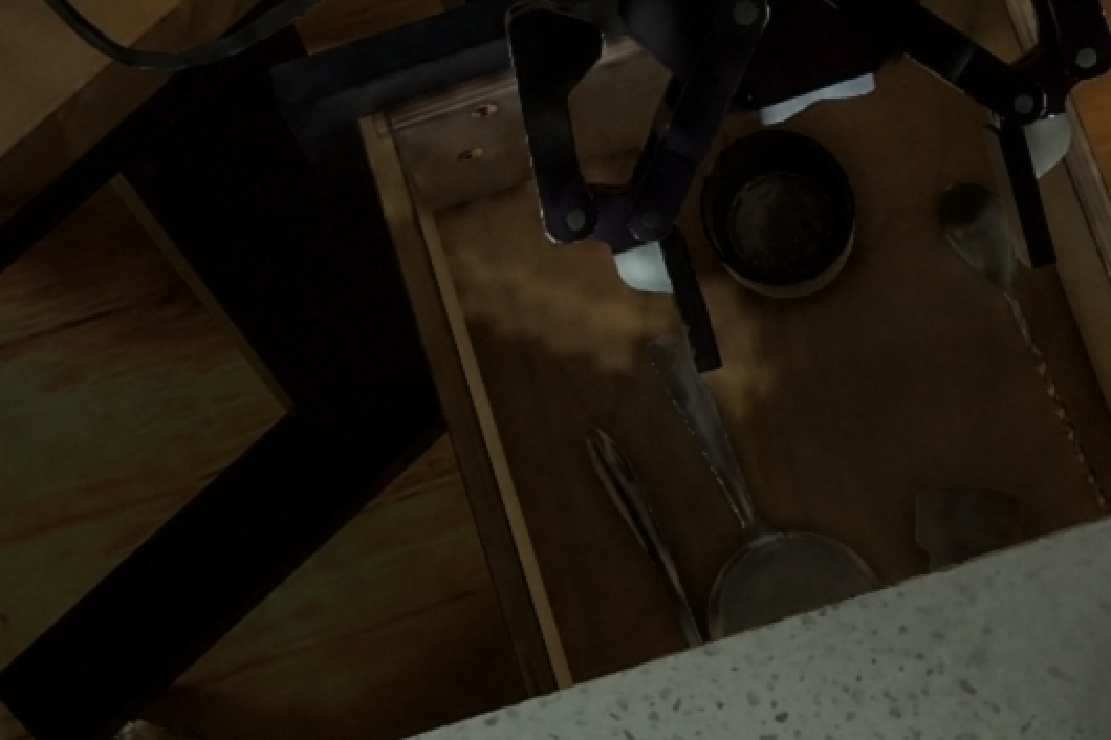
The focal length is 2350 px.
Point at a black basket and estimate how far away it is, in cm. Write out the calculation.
Location: (789, 154)
Opposite edges: (777, 129), (777, 297)
Size in pixels = 297 - 129 = 168 px
True size ≈ 7.0 cm
Distance = focal length * true size / size in pixels = 2350 * 7.0 / 168 = 97.9 cm
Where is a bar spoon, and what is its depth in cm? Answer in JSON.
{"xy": [984, 240], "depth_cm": 97.9}
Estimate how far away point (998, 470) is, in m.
0.958
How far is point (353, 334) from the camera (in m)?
1.335
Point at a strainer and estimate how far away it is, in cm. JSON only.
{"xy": [632, 491], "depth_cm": 95.5}
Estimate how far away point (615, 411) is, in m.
0.976
